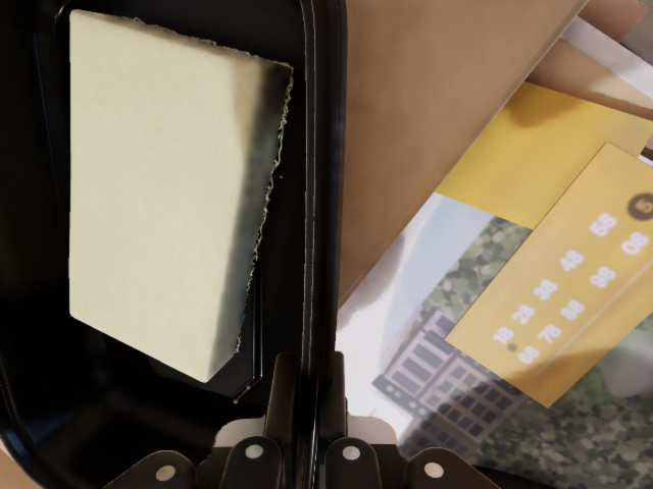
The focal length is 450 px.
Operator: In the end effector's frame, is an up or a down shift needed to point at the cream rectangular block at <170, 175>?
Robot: up
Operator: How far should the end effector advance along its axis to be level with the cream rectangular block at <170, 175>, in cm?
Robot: around 1.5 cm
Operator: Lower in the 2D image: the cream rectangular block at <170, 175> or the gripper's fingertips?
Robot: the gripper's fingertips
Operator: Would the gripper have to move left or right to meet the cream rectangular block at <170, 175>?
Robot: left
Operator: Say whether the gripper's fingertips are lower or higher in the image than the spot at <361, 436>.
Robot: higher
